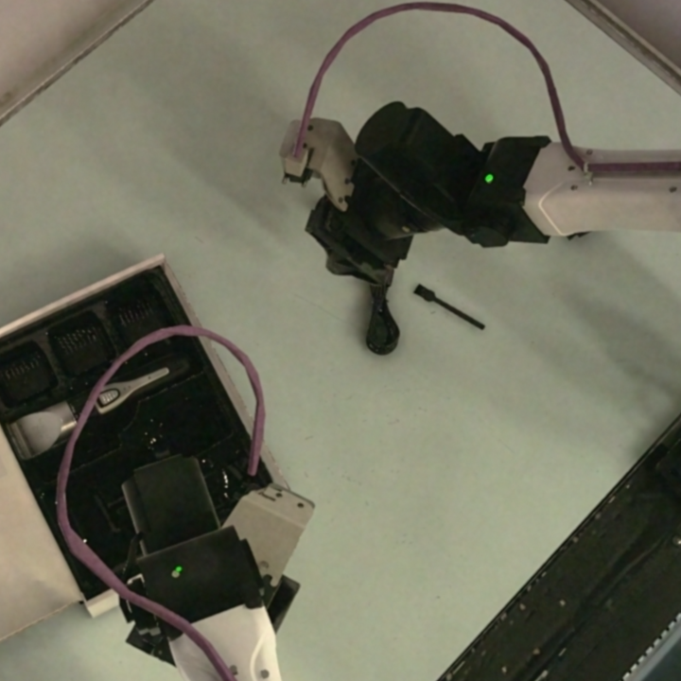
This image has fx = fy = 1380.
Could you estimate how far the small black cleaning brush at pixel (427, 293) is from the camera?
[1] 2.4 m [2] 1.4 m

2

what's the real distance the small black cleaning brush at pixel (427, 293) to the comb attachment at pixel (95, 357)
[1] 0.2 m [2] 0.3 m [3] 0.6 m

2

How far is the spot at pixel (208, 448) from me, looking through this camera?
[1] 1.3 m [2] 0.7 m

1

